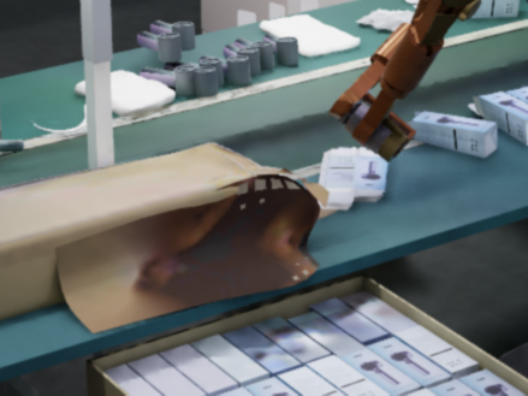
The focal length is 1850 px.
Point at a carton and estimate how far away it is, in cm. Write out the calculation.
Pixel: (503, 113)
Edges: (505, 131), (520, 99)
Apparent size = √((520 − 505)² + (131 − 99)²) = 35 px
Physical size ≈ 7.3 cm
Depth = focal length × physical size ÷ apparent size = 1850 × 7.3 ÷ 35 = 385.9 cm
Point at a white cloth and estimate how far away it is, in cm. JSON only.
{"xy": [130, 92], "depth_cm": 394.2}
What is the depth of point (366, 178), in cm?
353.2
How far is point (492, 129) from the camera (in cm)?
367.8
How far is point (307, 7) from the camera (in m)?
4.92
